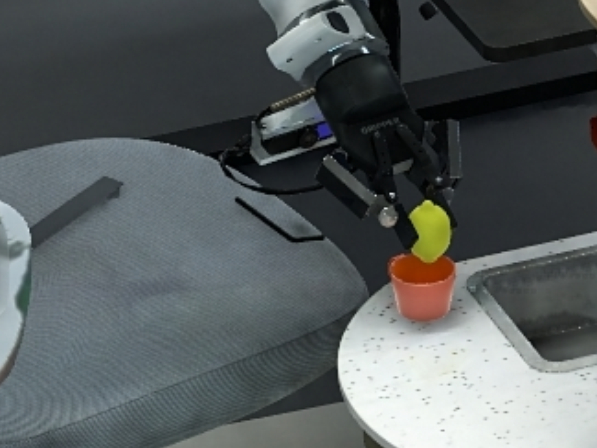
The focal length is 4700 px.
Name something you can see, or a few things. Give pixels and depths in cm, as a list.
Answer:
- orange-red cup (416, 303): 409.4 cm
- yellow lemon (430, 221): 407.1 cm
- chair (112, 322): 430.5 cm

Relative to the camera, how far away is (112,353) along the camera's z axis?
4257mm

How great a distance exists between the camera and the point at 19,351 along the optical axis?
4270 millimetres

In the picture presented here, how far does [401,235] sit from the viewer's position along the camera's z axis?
4087 mm

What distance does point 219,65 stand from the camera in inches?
225.61

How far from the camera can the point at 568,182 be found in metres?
5.449

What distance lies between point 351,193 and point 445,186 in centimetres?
8.6

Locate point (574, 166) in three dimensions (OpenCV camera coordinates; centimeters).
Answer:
(32.1, -6.7, 548.2)

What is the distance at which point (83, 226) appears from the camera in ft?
14.620

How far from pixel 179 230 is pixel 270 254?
9.6cm

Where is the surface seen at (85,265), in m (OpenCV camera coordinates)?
(-0.199, 0.039, 4.395)

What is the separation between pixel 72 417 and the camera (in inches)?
164.51

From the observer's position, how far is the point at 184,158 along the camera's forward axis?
15.063ft

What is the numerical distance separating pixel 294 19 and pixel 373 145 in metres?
0.136

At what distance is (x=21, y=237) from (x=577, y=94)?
5.562ft
